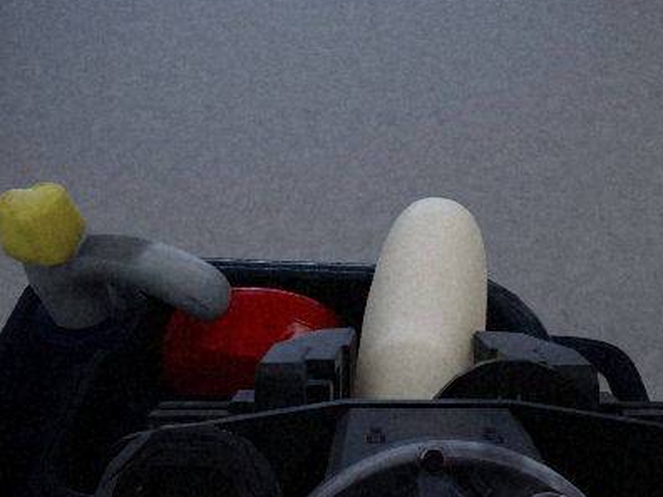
> So how far away from us is the spot at (513, 230) in this picture?
A. 105 cm B. 226 cm
A.
> How much distance separates the camera from the grey faucet at (44, 215)?
A. 34 cm B. 23 cm
B.
> Let me know the depth of the spot at (524, 350).
A. 16 cm B. 7 cm
A.
> What's the camera depth reading for the spot at (611, 24)?
A. 73 cm B. 270 cm C. 140 cm D. 519 cm
C.
> Can you tell me whether the spot at (96, 310) or the spot at (357, 467) is closer to the camera?
A. the spot at (357, 467) B. the spot at (96, 310)
A.
> Let me know the depth of the spot at (349, 189).
A. 535 cm B. 113 cm C. 1164 cm D. 246 cm
B.
> What depth does the camera see the spot at (196, 474) at?
A. 19 cm B. 13 cm
B.
> Find the distance between the spot at (196, 474) and the grey faucet at (44, 215).
A. 26 cm B. 13 cm
B.
